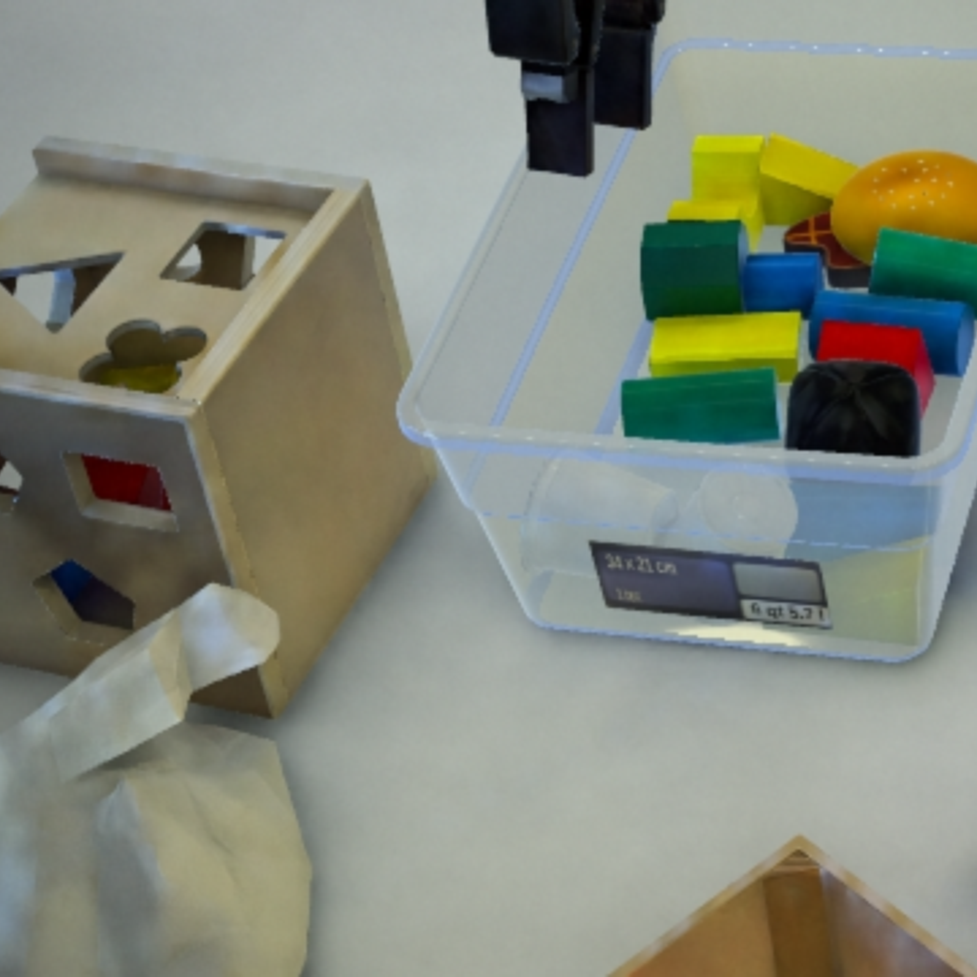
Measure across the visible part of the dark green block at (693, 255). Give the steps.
Physical size ≈ 3.7 cm
Opposite edges: (692, 223), (697, 314)
Apparent size = sqrt((697 - 692)^2 + (314 - 223)^2) = 91 px
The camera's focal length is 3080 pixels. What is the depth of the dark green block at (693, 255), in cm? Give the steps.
Depth = focal length * physical size / apparent size = 3080 * 3.7 / 91 = 125.2 cm
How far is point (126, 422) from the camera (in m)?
1.035
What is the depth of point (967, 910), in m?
1.009
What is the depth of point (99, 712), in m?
1.034
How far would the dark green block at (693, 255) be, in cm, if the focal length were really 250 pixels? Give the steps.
Depth = focal length * physical size / apparent size = 250 * 3.7 / 91 = 10.2 cm
